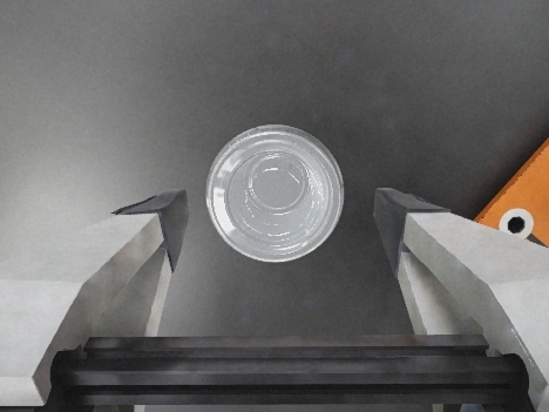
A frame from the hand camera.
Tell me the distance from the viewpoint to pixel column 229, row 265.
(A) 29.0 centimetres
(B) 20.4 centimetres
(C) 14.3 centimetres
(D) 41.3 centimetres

B

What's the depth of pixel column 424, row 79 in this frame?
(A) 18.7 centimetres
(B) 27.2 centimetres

A

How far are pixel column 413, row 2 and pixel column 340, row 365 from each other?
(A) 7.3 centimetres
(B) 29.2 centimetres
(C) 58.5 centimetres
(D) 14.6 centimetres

D

